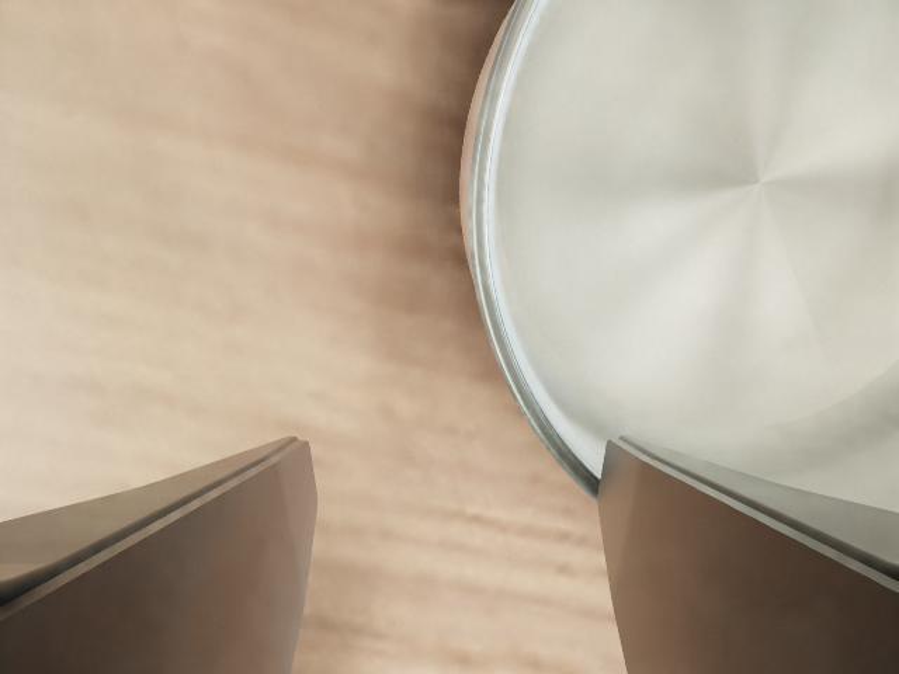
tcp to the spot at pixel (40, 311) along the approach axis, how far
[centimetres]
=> Approx. 2.8 centimetres.
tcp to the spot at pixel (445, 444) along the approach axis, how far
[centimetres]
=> Approx. 2.5 centimetres.
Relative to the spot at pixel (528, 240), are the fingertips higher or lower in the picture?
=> In the picture, the fingertips appear lower than the spot at pixel (528, 240).
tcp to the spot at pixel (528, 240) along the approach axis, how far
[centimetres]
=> Approx. 4.0 centimetres.
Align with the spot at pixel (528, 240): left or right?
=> Should be right.
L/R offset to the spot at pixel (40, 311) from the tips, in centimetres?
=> Estimate: 5.8 centimetres to the left.
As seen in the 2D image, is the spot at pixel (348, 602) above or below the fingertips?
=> In the 2D image, the spot at pixel (348, 602) is below the fingertips.
